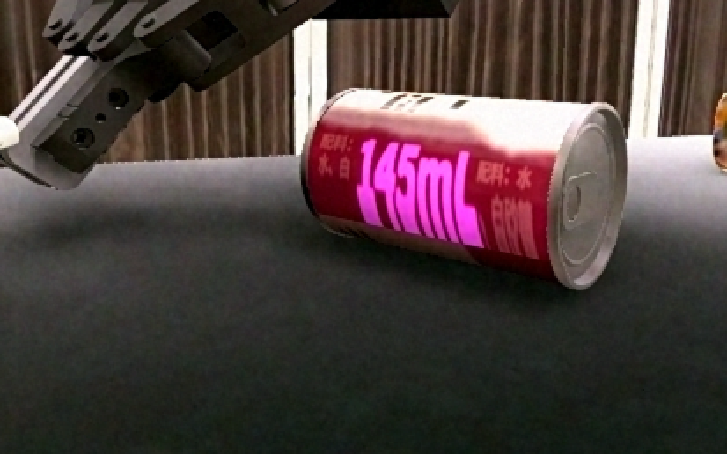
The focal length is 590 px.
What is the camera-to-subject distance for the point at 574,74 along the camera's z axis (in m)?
0.883

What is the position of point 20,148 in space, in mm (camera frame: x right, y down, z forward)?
(-91, -25, 198)

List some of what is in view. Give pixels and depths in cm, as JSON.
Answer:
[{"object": "drink can", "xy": [402, 171], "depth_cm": 16.6}]

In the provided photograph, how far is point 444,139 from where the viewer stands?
0.158 m

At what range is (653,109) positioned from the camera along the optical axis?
2.807ft

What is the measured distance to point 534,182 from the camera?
13.8 centimetres

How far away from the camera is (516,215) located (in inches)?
5.61

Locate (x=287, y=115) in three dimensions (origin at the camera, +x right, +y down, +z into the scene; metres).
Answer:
(-0.095, -0.186, 0.988)

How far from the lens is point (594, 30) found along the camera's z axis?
2.816 feet

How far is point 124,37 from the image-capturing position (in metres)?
0.203

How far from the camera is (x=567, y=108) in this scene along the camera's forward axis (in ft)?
0.476
